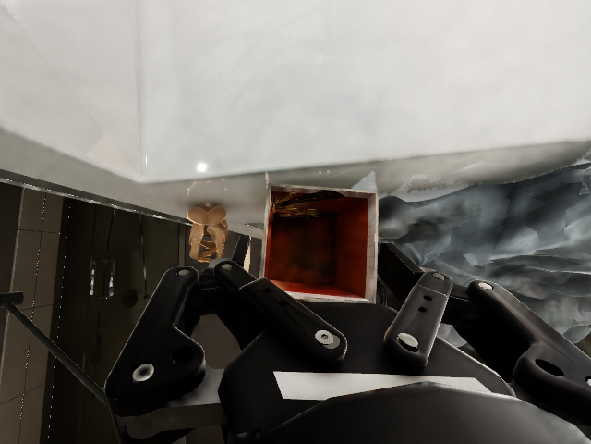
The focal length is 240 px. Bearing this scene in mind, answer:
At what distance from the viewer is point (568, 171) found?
156mm

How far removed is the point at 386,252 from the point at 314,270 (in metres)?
0.094

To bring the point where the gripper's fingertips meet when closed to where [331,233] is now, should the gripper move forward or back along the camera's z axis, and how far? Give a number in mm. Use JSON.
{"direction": "forward", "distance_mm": 69}

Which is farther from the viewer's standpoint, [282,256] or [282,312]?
[282,256]

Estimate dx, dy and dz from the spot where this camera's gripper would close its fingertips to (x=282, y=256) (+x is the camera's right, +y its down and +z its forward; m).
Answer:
(-0.025, 0.018, 0.060)

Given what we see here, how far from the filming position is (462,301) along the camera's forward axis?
0.383ft

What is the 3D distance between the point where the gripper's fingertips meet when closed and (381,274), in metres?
0.049

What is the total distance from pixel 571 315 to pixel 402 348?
187 millimetres

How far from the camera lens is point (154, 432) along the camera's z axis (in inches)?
2.40

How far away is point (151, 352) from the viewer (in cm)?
6.5

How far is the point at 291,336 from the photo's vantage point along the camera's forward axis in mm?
74

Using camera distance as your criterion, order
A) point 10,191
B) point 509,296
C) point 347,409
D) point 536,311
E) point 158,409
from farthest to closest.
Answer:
point 10,191 → point 536,311 → point 509,296 → point 158,409 → point 347,409

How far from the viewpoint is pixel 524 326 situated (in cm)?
9.5

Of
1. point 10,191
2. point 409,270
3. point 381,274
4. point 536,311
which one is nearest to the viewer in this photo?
point 409,270

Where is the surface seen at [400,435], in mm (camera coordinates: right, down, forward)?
(14, 29, 34)

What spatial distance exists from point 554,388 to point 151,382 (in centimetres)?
10.8

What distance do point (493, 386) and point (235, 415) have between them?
70 millimetres

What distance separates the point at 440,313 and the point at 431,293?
0.037 feet

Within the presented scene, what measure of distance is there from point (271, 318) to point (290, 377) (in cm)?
1.9

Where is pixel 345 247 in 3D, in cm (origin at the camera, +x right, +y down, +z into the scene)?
(4.1, 2.3, 21.1)

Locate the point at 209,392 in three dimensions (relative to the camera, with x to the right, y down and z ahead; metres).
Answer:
(-0.024, 0.047, 0.065)

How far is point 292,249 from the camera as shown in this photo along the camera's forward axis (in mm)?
236

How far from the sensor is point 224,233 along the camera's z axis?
21.5cm

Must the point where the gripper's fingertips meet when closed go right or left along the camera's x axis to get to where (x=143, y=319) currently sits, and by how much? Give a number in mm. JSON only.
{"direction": "left", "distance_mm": 61}

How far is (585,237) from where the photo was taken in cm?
12.2

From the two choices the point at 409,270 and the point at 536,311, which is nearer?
the point at 409,270

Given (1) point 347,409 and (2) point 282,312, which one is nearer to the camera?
(1) point 347,409
